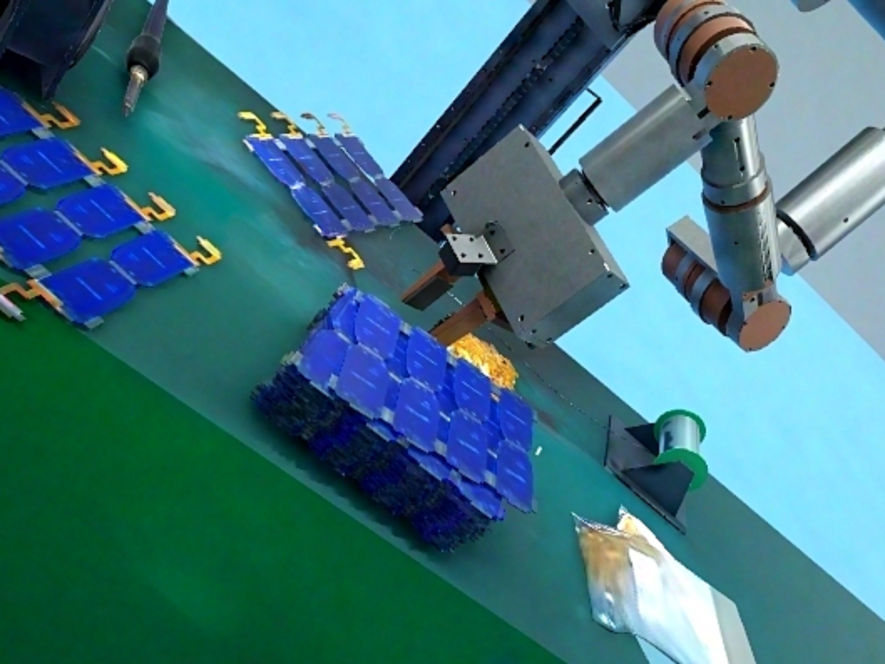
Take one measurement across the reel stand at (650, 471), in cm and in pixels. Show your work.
True size ≈ 9.4 cm
Edges: (608, 471), (707, 471)
Apparent size = 707 - 608 = 99 px
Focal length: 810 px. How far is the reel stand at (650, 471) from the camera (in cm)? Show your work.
Distance = focal length * true size / apparent size = 810 * 9.4 / 99 = 76.9 cm
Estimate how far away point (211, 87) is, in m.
0.695
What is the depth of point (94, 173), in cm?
53.2
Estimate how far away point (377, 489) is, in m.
0.529
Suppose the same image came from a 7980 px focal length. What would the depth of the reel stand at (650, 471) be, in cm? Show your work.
Distance = focal length * true size / apparent size = 7980 * 9.4 / 99 = 757.7 cm
